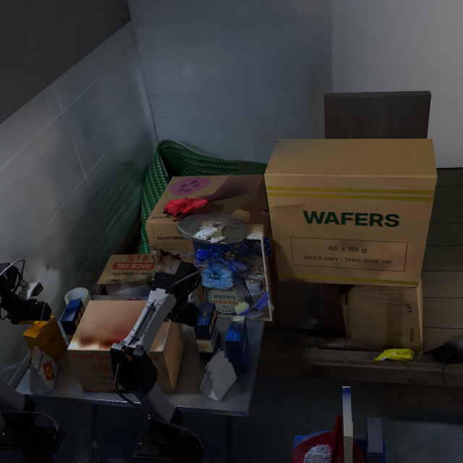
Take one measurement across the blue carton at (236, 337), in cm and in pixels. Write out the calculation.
Real span: about 18.5 cm
Opposite edges: (236, 316), (236, 371)
Span in the image = 371 - 316 = 55 px
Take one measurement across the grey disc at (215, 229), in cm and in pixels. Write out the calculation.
Real span: about 25.3 cm
Opposite edges: (176, 229), (247, 229)
Span in the image = 247 - 176 = 71 px
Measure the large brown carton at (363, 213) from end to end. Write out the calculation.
Real span: about 48.9 cm
Opposite edges: (270, 213), (430, 213)
Span in the image = 430 - 270 = 160 px
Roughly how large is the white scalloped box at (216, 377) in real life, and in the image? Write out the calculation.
Real span: about 13.3 cm
Opposite edges: (204, 394), (228, 362)
Span in the image = sqrt((228 - 204)^2 + (394 - 362)^2) = 40 px
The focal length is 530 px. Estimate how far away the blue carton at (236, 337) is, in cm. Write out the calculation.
Distance = focal length * real span / span in the image = 530 * 18.5 / 55 = 178.3 cm
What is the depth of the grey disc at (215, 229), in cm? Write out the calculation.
Distance = focal length * real span / span in the image = 530 * 25.3 / 71 = 188.9 cm
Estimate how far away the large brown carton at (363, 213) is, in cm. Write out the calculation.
Distance = focal length * real span / span in the image = 530 * 48.9 / 160 = 162.0 cm
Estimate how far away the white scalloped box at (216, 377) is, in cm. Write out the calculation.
Distance = focal length * real span / span in the image = 530 * 13.3 / 40 = 176.2 cm
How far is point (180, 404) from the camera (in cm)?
171.9
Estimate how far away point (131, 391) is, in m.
1.377
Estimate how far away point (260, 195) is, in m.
2.131
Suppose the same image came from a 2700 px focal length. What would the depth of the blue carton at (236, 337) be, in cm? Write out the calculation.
Distance = focal length * real span / span in the image = 2700 * 18.5 / 55 = 908.2 cm
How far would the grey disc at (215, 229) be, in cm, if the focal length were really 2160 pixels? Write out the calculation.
Distance = focal length * real span / span in the image = 2160 * 25.3 / 71 = 769.7 cm
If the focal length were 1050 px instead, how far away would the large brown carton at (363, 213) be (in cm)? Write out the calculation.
Distance = focal length * real span / span in the image = 1050 * 48.9 / 160 = 320.9 cm
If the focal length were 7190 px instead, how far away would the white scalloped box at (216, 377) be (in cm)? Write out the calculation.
Distance = focal length * real span / span in the image = 7190 * 13.3 / 40 = 2390.7 cm
